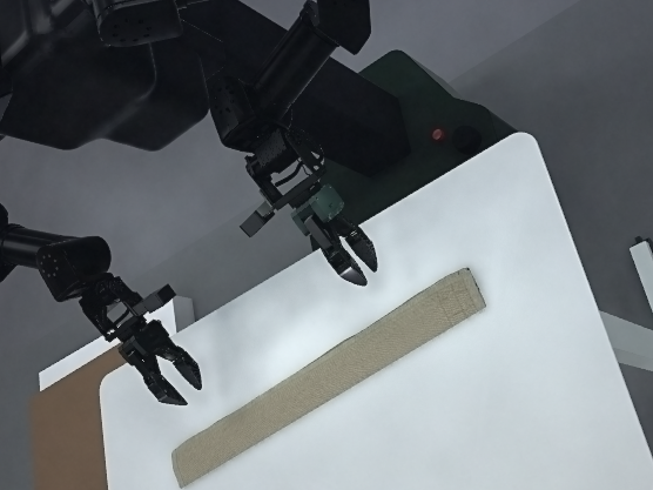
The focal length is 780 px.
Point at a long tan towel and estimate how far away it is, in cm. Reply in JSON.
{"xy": [424, 319], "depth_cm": 128.9}
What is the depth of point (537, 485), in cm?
113.1
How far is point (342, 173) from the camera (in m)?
2.11
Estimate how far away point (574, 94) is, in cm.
210.2
